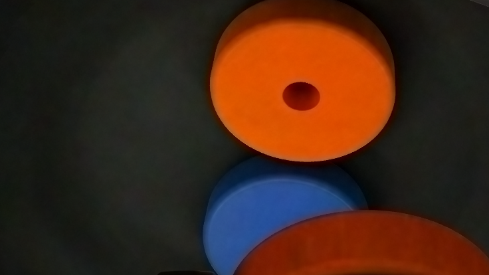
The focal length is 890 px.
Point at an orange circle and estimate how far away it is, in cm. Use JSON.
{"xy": [297, 107], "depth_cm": 18.0}
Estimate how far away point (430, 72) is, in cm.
19.0
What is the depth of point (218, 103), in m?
0.178
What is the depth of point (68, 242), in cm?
21.0
